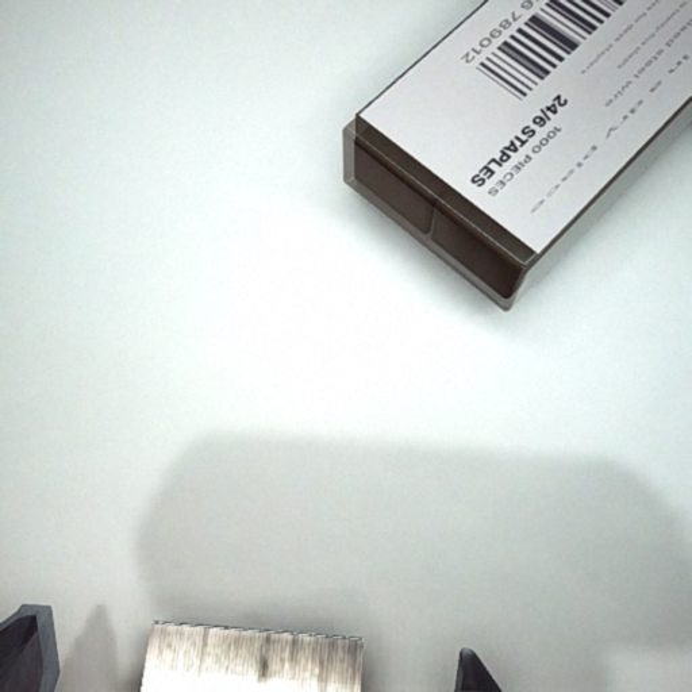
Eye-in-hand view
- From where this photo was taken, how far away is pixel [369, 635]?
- about 12.1 cm
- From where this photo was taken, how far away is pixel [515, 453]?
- about 13.1 cm
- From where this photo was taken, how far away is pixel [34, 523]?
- about 12.7 cm
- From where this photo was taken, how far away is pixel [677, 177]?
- about 15.0 cm
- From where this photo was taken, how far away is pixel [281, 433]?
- about 13.2 cm
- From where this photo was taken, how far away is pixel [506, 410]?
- about 13.3 cm
